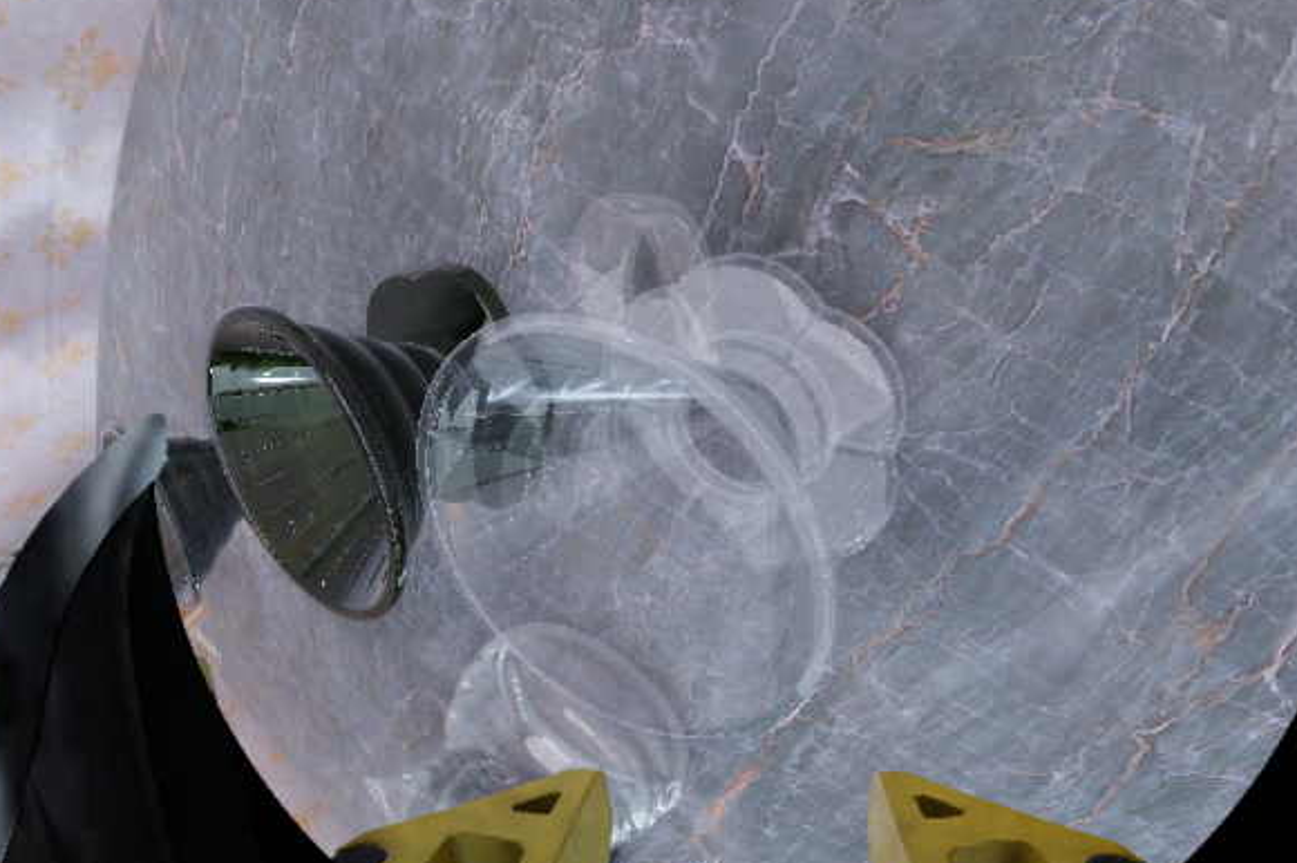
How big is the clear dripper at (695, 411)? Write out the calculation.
Real span ≈ 12.5 cm
Endpoints: (537, 683), (781, 264)
Apparent span = sqrt((781 - 537)^2 + (683 - 264)^2) = 485 px
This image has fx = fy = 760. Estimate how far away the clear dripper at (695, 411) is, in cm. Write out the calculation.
Depth = focal length * real span / apparent span = 760 * 12.5 / 485 = 19.6 cm
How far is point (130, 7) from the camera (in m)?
0.296
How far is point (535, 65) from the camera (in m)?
0.217
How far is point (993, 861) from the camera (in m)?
0.076
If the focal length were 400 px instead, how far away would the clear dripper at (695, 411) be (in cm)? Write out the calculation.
Depth = focal length * real span / apparent span = 400 * 12.5 / 485 = 10.3 cm
